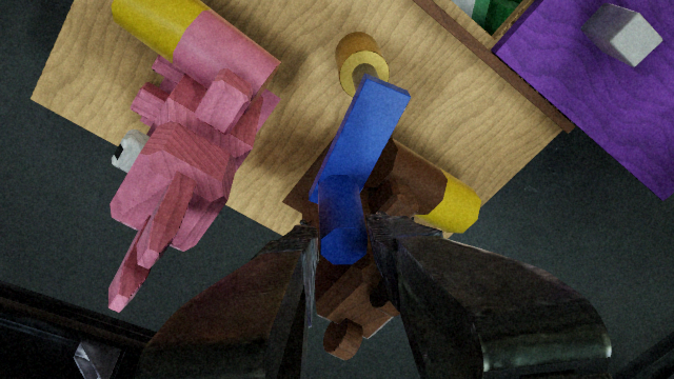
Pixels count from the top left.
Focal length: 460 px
### If I'm looking through this camera, how far away is the rabbit located at (156, 200), in centimeters? Number only.
14.2

### If I'm looking through this camera, how far away is pixel (233, 159), in centimeters? Number only.
16.5

### If I'm looking through this camera, how far away is pixel (35, 278), in centimeters? Number only.
32.4

### If I'm looking through this camera, how far away is pixel (96, 237), in centimeters? Number only.
30.8

